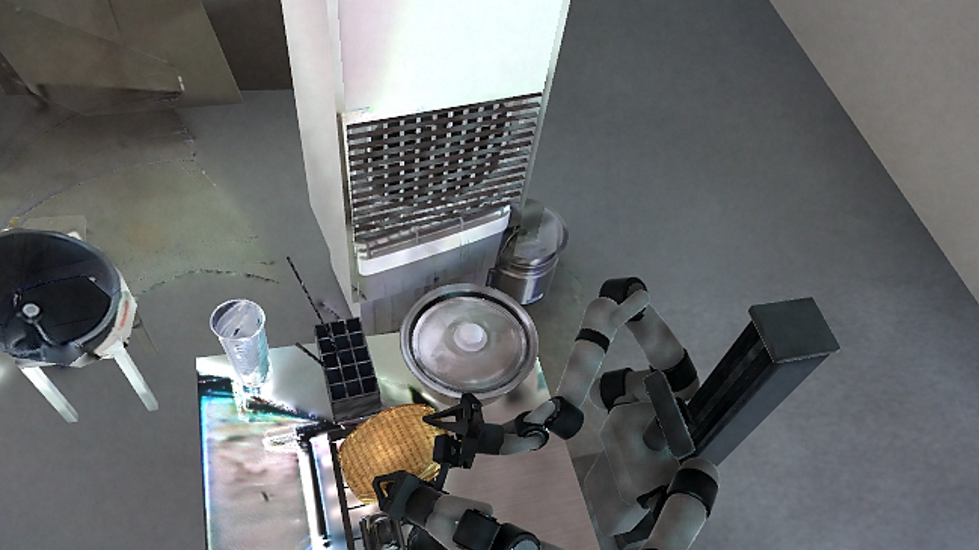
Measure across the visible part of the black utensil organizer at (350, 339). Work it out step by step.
Actual size ≈ 20.1 cm
Opposite edges: (337, 320), (359, 417)
Size in pixels = √((359 − 337)² + (417 − 320)²) = 99 px
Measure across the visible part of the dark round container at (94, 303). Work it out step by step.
Actual size ≈ 32.6 cm
Opposite edges: (42, 361), (61, 232)
Size in pixels = √((61 − 42)² + (361 − 232)²) = 130 px
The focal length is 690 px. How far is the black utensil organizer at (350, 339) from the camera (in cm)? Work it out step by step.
Depth = focal length × actual size / size in pixels = 690 × 20.1 / 99 = 140.1 cm
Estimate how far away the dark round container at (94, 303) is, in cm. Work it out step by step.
Depth = focal length × actual size / size in pixels = 690 × 32.6 / 130 = 173.0 cm
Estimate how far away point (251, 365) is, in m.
1.315
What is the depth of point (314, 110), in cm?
172.9
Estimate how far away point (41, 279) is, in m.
1.746
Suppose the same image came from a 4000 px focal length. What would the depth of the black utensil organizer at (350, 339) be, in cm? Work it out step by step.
Depth = focal length × actual size / size in pixels = 4000 × 20.1 / 99 = 812.1 cm
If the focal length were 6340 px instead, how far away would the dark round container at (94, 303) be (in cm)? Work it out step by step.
Depth = focal length × actual size / size in pixels = 6340 × 32.6 / 130 = 1589.9 cm
